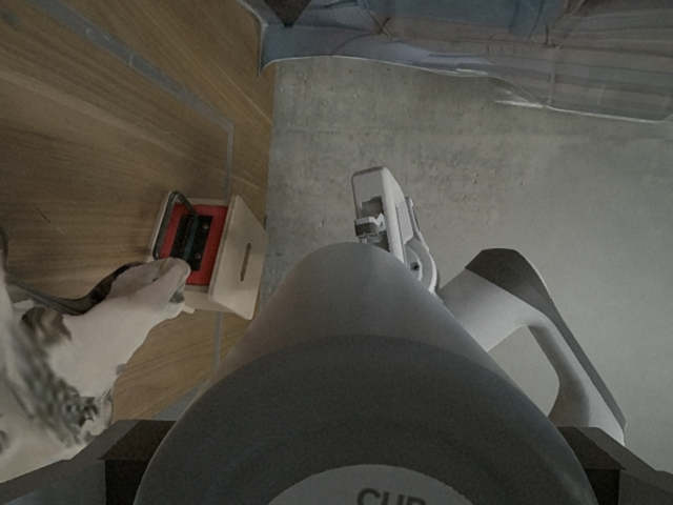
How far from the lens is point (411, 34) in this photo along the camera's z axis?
763 mm

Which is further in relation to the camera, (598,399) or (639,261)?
(639,261)

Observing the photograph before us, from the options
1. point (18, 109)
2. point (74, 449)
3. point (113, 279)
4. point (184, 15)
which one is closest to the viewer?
point (74, 449)

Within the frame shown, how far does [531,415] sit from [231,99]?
0.778 m

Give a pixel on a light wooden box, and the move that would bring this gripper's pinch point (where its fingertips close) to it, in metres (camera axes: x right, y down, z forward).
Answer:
(224,286), offset (-0.153, 0.001, 0.420)

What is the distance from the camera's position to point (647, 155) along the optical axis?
848 mm

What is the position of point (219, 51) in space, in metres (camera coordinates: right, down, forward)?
(-0.205, -0.353, 0.665)

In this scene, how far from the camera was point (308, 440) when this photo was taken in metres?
0.052

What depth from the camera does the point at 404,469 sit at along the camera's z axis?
0.052 m

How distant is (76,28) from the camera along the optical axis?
1.248ft

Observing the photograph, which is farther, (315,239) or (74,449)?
(315,239)

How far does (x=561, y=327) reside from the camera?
44.1 centimetres

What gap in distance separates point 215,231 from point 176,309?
8.84 inches

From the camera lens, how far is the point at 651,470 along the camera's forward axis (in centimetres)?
6.4

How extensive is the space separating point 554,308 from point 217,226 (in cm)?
43.8

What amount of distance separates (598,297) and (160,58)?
0.978m

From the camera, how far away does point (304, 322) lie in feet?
0.214

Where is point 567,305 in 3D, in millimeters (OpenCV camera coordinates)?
(532, 122, 875)
